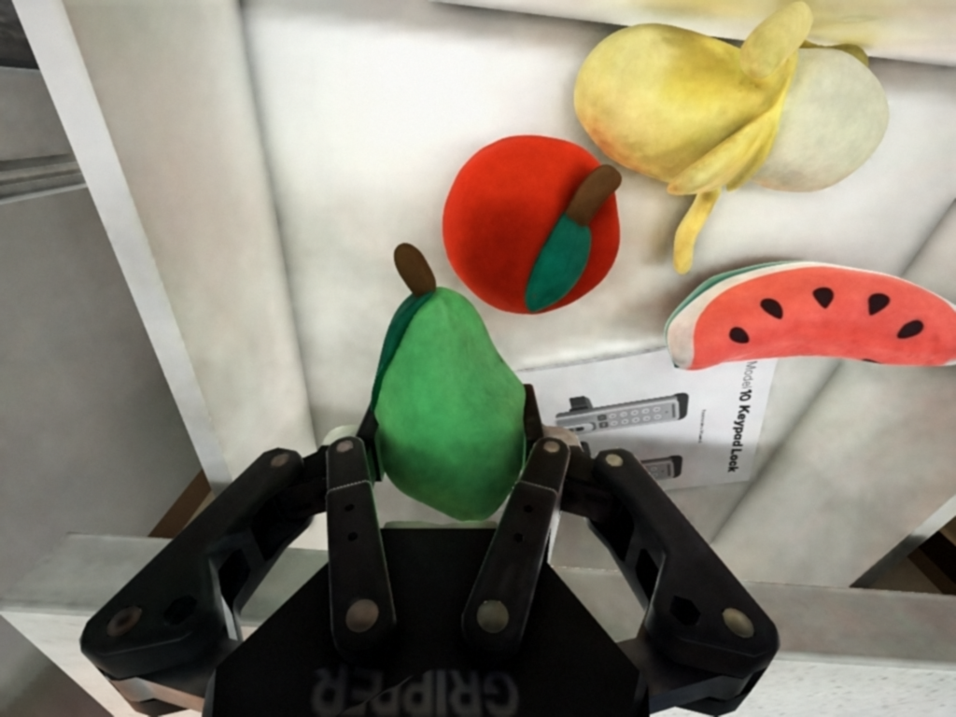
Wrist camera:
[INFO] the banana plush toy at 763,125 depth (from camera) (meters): 0.140
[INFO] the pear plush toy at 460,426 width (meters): 0.058
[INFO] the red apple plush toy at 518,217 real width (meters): 0.077
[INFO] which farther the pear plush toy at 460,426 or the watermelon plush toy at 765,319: watermelon plush toy
